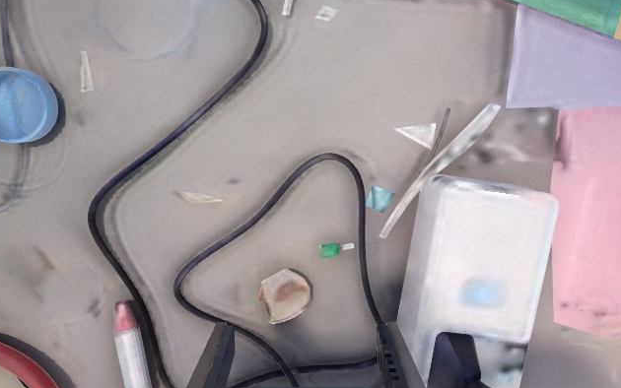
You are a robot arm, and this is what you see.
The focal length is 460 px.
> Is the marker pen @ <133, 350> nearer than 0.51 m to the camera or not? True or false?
true
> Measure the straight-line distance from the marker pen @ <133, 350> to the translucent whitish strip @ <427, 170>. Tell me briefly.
Around 0.162 m, point to point.
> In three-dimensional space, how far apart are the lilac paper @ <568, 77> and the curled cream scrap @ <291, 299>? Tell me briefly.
Around 0.169 m, point to point.
